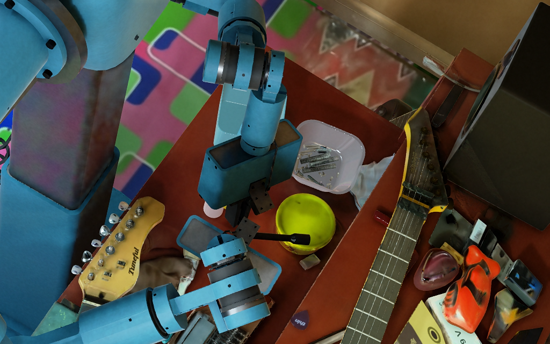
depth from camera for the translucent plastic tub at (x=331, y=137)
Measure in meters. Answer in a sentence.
From the viewpoint of this photo, the translucent plastic tub at (x=331, y=137) is 2.21 m away.
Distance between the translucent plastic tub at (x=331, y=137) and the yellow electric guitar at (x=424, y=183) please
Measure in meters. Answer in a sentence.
Going straight from the translucent plastic tub at (x=331, y=137) to the yellow electric guitar at (x=424, y=183) covers 0.38 m.
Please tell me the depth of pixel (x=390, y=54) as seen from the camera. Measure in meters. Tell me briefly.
Pixel (x=390, y=54) lies at roughly 3.40 m from the camera.
